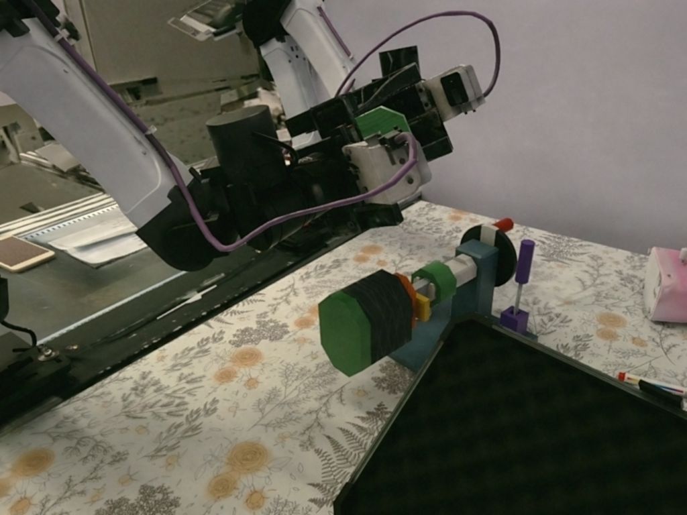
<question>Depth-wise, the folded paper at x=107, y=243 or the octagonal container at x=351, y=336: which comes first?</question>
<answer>the octagonal container</answer>
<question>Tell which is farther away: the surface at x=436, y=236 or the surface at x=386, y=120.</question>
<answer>the surface at x=436, y=236</answer>
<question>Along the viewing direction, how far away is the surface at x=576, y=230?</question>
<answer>43.4 inches</answer>
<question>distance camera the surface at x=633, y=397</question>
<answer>16.4 inches</answer>
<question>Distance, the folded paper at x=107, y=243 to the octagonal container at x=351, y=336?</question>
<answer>25.3 inches</answer>
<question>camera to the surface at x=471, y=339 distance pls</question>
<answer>19.6 inches</answer>
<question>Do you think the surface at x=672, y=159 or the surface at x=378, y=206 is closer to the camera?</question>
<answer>the surface at x=378, y=206</answer>
